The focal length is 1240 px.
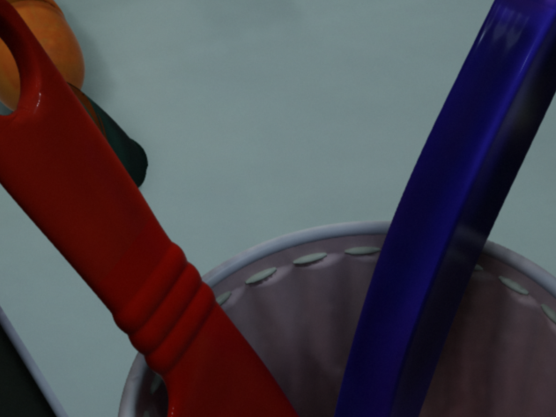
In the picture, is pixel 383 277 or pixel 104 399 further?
pixel 104 399

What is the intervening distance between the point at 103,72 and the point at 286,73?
7.5cm

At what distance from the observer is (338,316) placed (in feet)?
0.949

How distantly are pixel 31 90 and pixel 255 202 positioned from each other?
220 millimetres

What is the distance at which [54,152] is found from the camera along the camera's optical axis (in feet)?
0.735

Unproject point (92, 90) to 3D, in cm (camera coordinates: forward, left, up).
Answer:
(49.7, 7.4, 4.7)

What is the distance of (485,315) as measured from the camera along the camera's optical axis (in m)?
0.278

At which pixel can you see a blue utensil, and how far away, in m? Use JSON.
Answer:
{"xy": [518, 67], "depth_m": 0.240}

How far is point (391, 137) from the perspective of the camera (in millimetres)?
460

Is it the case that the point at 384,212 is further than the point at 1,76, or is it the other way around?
the point at 1,76

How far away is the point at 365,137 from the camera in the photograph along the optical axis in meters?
0.461

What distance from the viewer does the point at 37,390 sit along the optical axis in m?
0.395

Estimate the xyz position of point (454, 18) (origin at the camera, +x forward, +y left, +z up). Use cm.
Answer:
(51.1, -7.2, 7.8)

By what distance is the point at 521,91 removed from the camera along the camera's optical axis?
242mm

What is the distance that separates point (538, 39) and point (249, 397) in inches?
3.59

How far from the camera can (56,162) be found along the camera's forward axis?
224 millimetres

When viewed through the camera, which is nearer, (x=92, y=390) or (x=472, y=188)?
(x=472, y=188)

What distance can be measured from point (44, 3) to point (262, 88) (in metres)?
0.090
